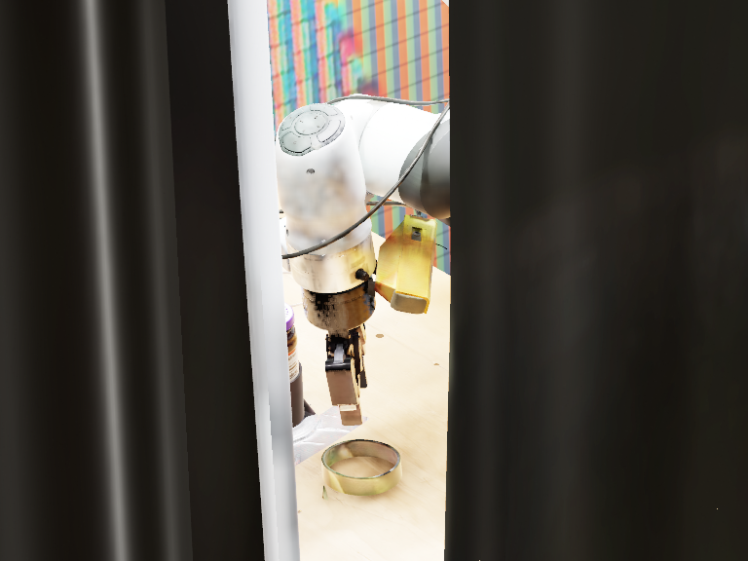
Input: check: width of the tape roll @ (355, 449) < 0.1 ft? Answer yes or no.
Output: No
